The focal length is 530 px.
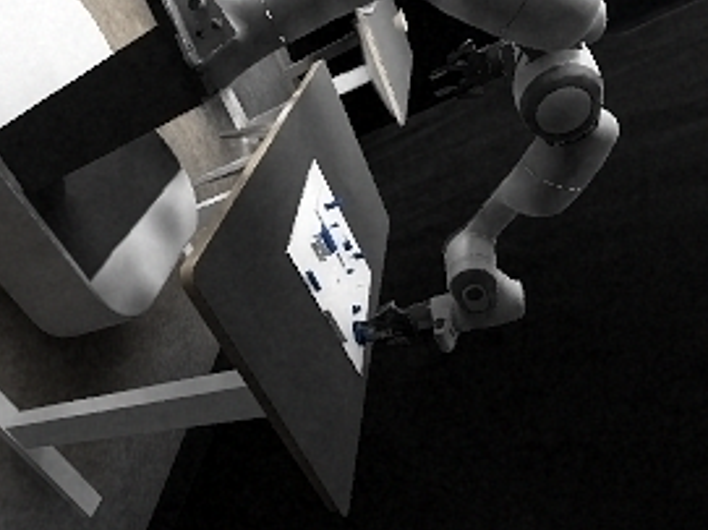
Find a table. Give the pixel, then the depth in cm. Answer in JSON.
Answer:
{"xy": [374, 63], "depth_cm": 266.5}

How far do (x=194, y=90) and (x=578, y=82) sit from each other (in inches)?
22.10

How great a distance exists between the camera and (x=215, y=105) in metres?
2.66

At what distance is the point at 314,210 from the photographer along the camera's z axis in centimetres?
126.2

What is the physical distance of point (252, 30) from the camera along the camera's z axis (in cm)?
85.4

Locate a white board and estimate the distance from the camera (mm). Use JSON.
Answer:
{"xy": [333, 265], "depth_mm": 1287}

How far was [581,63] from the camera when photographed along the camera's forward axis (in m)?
0.88

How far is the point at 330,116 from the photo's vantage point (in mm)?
1624

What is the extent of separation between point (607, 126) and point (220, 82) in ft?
2.00

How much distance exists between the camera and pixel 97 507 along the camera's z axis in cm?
130.2

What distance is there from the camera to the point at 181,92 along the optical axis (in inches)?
35.15

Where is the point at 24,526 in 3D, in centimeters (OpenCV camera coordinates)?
(-81.0, 64.0, 107.9)

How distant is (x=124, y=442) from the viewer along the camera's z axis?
146.2 cm

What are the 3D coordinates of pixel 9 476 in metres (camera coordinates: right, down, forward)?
(-0.846, 0.516, 1.076)

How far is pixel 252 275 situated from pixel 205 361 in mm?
1224
